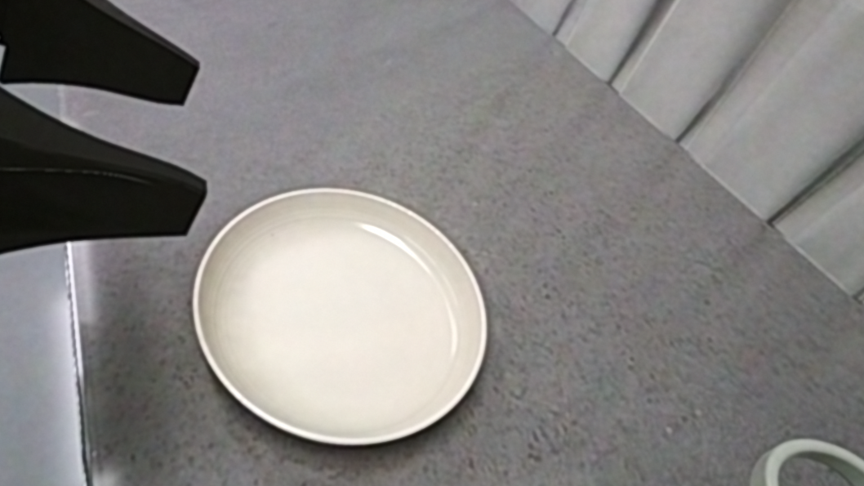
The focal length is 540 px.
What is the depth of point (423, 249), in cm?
43.4
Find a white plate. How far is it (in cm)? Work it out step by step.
Location: (288, 283)
Opposite edges: (194, 316), (485, 316)
Size in the image = 485 − 194 = 291 px
Real size ≈ 19.7 cm
Depth = focal length × real size ÷ size in the image = 540 × 19.7 ÷ 291 = 36.6 cm
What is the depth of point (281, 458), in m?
0.314
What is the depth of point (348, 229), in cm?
44.3
